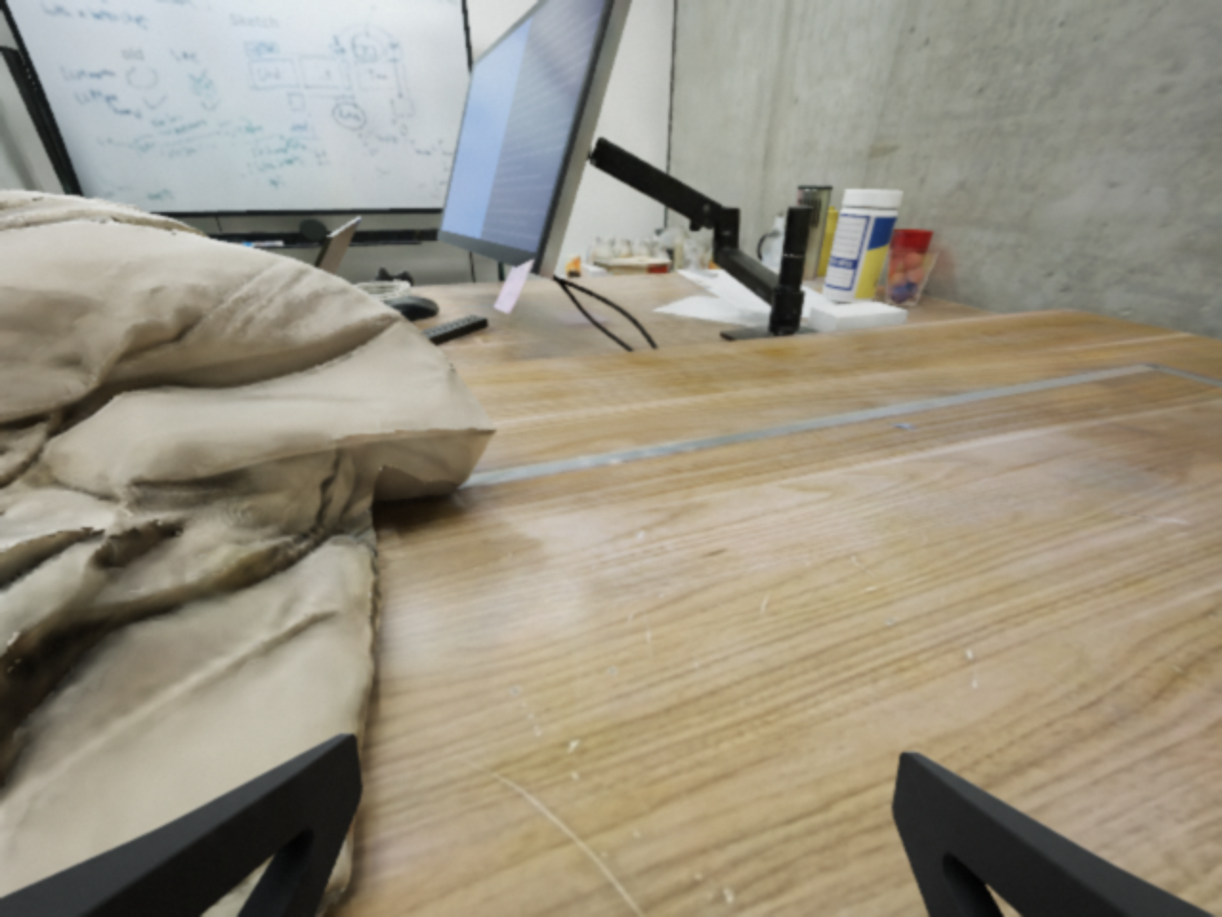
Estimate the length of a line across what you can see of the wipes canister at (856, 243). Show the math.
Physical size ≈ 10.5 cm
Endpoints: (834, 238), (887, 250)
Apparent size = sqrt((887 - 834)^2 + (250 - 238)^2) = 54 px
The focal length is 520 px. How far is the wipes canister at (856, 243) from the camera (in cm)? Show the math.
Depth = focal length * physical size / apparent size = 520 * 10.5 / 54 = 101.1 cm
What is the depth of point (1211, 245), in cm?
73.3
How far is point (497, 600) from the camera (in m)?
0.28
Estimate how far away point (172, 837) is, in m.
0.06
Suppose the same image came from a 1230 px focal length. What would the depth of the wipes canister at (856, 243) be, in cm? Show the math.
Depth = focal length * physical size / apparent size = 1230 * 10.5 / 54 = 239.2 cm
